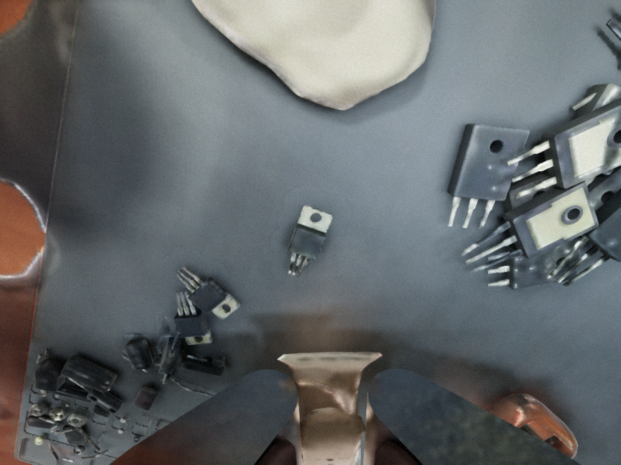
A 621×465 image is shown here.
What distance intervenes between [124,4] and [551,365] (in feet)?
0.630

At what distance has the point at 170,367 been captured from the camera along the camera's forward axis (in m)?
0.107

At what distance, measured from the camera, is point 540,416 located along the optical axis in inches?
4.46

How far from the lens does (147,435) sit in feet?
0.444

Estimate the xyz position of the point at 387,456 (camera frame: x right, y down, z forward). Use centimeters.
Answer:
(1.9, 5.7, 7.1)

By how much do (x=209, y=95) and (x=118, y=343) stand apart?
103 mm

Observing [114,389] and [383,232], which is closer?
[383,232]

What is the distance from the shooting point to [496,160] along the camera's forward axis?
81mm

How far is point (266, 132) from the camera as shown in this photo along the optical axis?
8.4 cm

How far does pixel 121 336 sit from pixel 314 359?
81 millimetres

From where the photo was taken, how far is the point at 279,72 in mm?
67

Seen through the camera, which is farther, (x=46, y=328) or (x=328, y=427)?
(x=46, y=328)

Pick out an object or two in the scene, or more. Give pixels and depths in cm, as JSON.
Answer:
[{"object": "large transistor", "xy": [479, 162], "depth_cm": 8.1}]

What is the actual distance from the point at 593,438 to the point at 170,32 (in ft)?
0.775

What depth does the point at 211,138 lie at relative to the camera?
85mm

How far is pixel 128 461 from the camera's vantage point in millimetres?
67

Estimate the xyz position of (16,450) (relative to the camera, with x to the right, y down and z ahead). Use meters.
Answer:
(-0.145, 0.108, 0.140)

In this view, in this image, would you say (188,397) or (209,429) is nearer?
(209,429)
